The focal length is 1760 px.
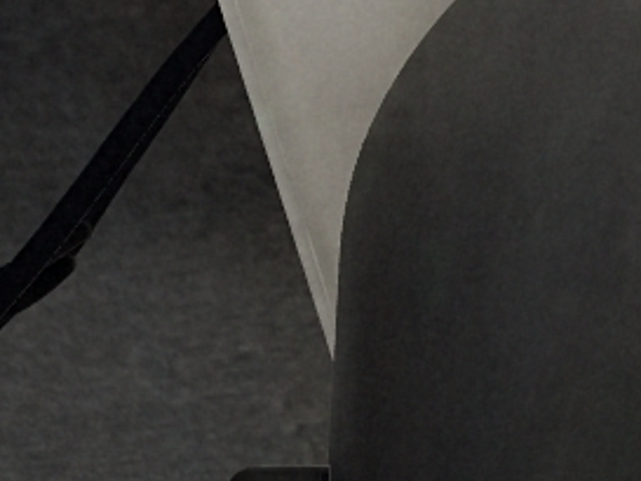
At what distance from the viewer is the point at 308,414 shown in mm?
1345

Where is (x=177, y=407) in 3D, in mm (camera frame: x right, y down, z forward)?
(-109, 127, 1346)

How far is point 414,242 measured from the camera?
0.364ft

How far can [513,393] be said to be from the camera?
92mm

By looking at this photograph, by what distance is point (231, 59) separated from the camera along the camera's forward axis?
110.4 centimetres

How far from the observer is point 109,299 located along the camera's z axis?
1264 mm

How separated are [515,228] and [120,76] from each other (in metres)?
1.032

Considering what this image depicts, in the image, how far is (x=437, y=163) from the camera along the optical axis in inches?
4.42

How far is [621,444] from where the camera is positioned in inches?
3.33

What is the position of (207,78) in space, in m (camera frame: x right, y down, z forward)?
(-0.071, -0.103, 1.116)

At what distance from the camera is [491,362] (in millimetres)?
95

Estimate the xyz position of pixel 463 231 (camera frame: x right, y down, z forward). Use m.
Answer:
(0.009, -0.001, 0.105)

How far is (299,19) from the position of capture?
15.7cm
